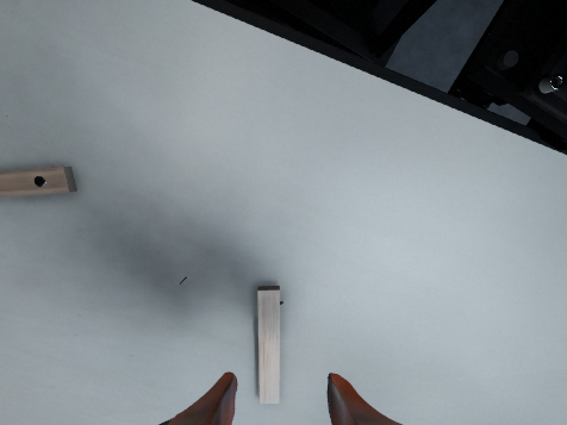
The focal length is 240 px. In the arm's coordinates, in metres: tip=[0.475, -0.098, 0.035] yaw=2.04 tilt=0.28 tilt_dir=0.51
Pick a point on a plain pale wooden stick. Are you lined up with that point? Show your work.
Plain pale wooden stick: at (270, 370)
Going straight down, the gripper lands at: (280, 331)
Gap right in the picture ~ -0.008 m
Gap up in the picture ~ -0.033 m
Picture right, in the arm's axes = (cos(yaw), sin(yaw)) = (cos(2.04), sin(2.04)) = (-0.452, 0.892)
Picture up, in the arm's axes = (-sin(yaw), cos(yaw)) = (-0.892, -0.452)
Move = gap right * picture right + gap up * picture up = -0.008 * (-0.452, 0.892) + (-0.033) * (-0.892, -0.452) = (0.033, 0.008) m
Target = tip + move = (0.475, -0.098) + (0.033, 0.008) = (0.508, -0.090) m
Length of the move = sqrt(0.033**2 + 0.008**2) = 0.034 m
Lined up (within 0.02 m)? 0.034 >= 0.02, so no
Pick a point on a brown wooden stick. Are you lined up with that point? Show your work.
Brown wooden stick: at (66, 185)
Going straight down, the gripper lands at: (280, 331)
Gap right in the picture ~ -0.147 m
Gap up in the picture ~ 0.123 m
Picture right, in the arm's axes = (cos(yaw), sin(yaw)) = (cos(2.04), sin(2.04)) = (-0.452, 0.892)
Picture up, in the arm's axes = (-sin(yaw), cos(yaw)) = (-0.892, -0.452)
Move = gap right * picture right + gap up * picture up = -0.147 * (-0.452, 0.892) + 0.123 * (-0.892, -0.452) = (-0.043, -0.187) m
Target = tip + move = (0.475, -0.098) + (-0.043, -0.187) = (0.432, -0.285) m
Length of the move = sqrt((-0.043)**2 + (-0.187)**2) = 0.192 m
Lined up (within 0.02 m)? 0.192 >= 0.02, so no
